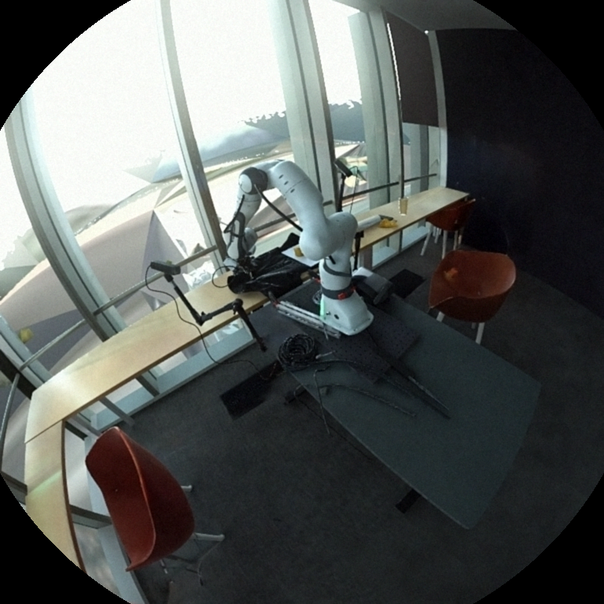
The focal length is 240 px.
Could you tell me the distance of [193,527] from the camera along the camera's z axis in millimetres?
591

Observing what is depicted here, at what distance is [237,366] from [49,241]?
1.624 meters

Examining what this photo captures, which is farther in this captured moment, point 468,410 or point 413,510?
point 413,510

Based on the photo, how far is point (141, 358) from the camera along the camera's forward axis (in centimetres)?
100.1

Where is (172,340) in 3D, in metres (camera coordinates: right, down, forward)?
(-0.653, 0.192, 1.077)

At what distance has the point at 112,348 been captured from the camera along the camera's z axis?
108.4cm

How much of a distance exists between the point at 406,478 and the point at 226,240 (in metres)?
1.206

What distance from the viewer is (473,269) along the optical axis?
1495 millimetres

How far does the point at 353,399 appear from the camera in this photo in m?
0.722

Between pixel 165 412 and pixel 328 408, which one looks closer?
pixel 328 408

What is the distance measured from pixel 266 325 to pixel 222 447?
3.116 feet

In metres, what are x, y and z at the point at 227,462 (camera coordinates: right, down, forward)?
(-0.466, 1.009, 1.217)

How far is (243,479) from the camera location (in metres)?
1.128

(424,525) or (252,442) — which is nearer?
(424,525)

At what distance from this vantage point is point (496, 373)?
0.655 meters

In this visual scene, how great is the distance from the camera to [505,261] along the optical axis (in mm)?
1197

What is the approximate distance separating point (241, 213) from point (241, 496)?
4.927ft

